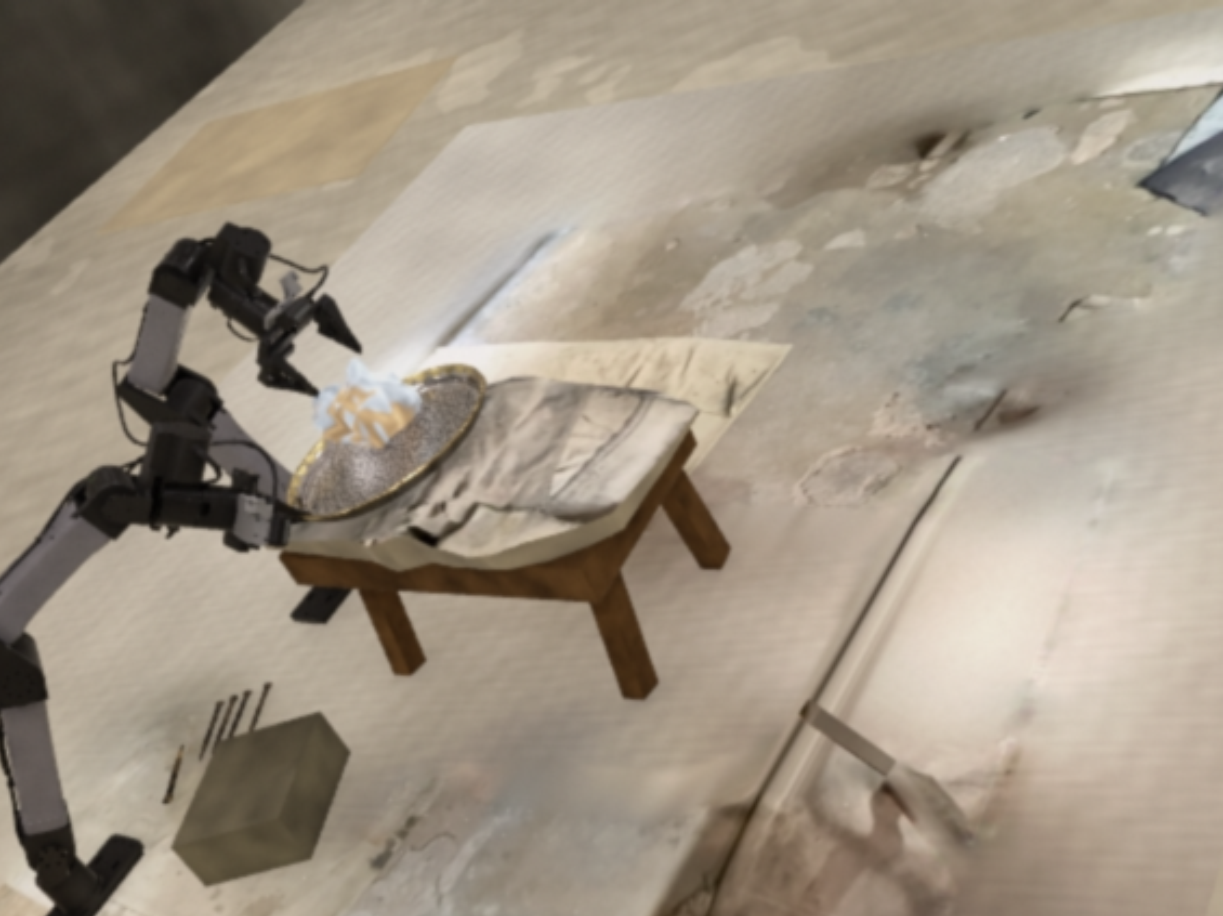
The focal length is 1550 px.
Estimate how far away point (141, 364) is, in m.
2.203
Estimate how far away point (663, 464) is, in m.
1.872
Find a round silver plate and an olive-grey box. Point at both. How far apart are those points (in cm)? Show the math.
Round silver plate: pixel (438, 434), depth ≈ 204.5 cm
Olive-grey box: pixel (250, 800), depth ≈ 199.3 cm
Offset across the image ≈ 52.9 cm
Depth offset = 204.5 - 199.3 = 5.2 cm
Total distance = √(offset across the image² + depth offset²) = √(52.9² + 5.2²) = 53.2 cm
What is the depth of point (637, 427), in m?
1.922
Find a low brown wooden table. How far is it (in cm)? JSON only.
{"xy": [382, 598], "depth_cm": 213.4}
